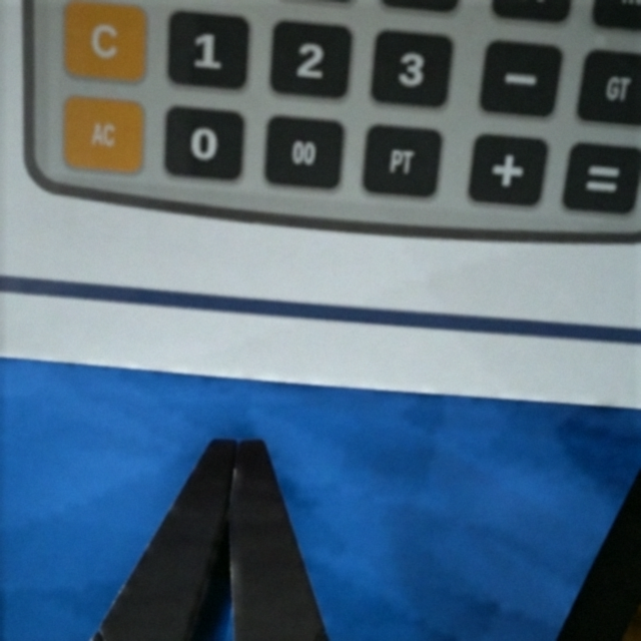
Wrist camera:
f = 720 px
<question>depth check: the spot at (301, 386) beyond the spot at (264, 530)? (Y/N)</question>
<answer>Y</answer>
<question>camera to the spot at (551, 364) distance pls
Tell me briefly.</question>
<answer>The depth is 10.0 cm.</answer>
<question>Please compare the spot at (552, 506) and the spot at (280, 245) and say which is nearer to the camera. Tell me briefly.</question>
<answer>The nearer one is the spot at (280, 245).</answer>
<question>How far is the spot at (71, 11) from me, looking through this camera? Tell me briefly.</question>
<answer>It's 8.8 cm away.</answer>
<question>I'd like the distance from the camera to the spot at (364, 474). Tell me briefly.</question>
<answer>About 14.6 cm from the camera.</answer>
